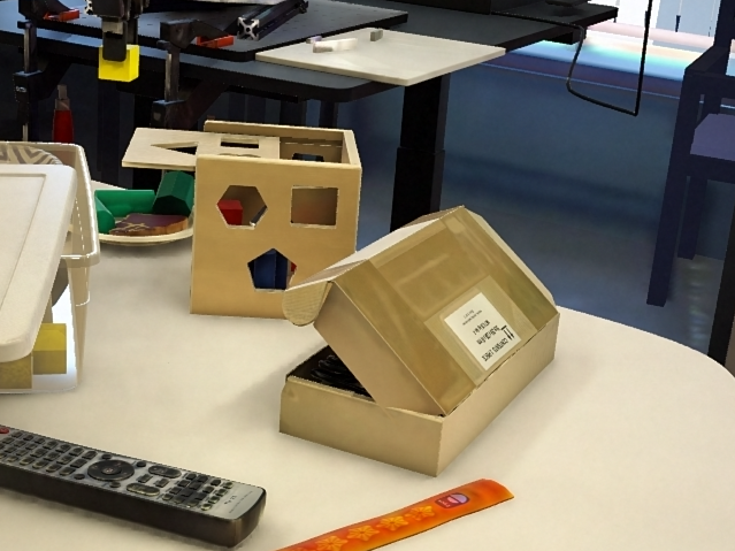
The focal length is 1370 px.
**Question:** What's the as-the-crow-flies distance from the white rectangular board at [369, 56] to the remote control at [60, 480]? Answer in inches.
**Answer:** 33.3 inches

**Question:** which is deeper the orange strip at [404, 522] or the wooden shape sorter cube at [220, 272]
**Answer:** The wooden shape sorter cube

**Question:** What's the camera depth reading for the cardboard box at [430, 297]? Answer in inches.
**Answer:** 39.8 inches

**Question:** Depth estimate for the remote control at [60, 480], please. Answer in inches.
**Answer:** 33.2 inches

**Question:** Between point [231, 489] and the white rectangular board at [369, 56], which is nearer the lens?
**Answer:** Point [231, 489]

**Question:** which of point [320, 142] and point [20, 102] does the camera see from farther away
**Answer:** Point [20, 102]

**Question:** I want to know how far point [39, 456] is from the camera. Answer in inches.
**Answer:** 34.2 inches

